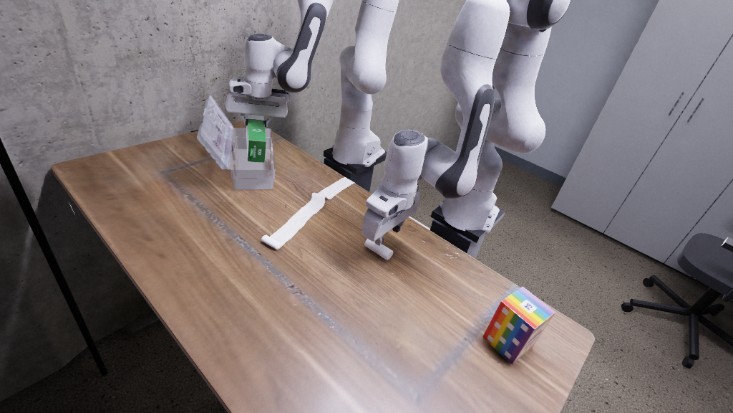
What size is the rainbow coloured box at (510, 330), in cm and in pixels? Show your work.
Real size ≈ 14.9 cm
Opposite edges: (496, 350), (537, 297)
Size in pixels = sqrt((537 - 496)^2 + (350 - 297)^2) = 67 px
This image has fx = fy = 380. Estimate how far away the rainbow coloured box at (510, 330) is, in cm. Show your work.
Depth = focal length * real size / size in pixels = 380 * 14.9 / 67 = 84.5 cm
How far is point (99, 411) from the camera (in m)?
1.410
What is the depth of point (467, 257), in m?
1.094
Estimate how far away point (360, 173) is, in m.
1.440
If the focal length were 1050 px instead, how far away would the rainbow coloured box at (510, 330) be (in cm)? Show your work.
Depth = focal length * real size / size in pixels = 1050 * 14.9 / 67 = 233.5 cm
